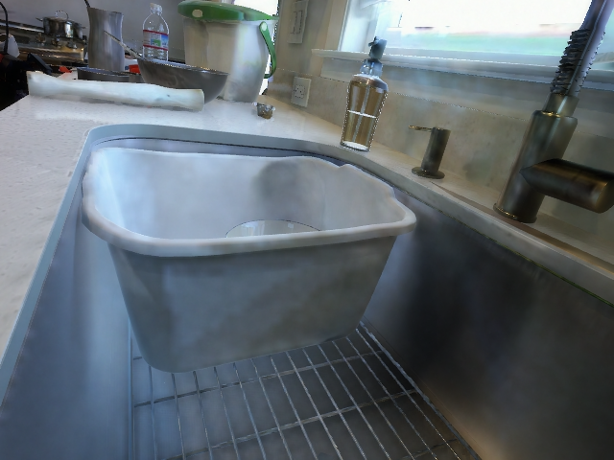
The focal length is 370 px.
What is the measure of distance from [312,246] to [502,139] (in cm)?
34.4

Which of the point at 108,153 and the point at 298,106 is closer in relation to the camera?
the point at 108,153

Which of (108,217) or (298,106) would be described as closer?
(108,217)

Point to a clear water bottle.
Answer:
(156, 34)

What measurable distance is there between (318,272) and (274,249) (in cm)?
7.0

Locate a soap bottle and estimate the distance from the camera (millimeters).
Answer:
[357, 137], 643 millimeters

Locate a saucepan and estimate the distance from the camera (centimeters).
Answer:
[68,29], 222.6 centimeters

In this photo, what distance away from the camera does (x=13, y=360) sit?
146 mm

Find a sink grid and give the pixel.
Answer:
(379, 344)

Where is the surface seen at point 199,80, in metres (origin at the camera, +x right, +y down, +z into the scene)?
(-0.216, -0.298, 0.741)

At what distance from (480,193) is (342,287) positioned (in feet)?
0.806

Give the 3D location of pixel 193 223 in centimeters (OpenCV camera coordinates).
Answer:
(-18.6, -1.0, 60.8)

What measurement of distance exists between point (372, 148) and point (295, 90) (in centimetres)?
55.3

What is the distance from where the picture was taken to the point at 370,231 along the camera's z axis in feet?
1.319

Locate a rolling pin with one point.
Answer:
[101, 90]

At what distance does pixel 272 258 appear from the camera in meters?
0.372

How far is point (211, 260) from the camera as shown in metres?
0.344

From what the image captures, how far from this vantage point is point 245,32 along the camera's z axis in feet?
3.027

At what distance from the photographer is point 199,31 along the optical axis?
38.20 inches

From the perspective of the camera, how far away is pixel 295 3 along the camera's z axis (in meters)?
1.211

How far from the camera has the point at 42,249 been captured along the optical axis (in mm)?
202

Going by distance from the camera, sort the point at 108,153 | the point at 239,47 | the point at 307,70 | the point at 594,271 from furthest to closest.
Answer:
the point at 307,70
the point at 239,47
the point at 108,153
the point at 594,271
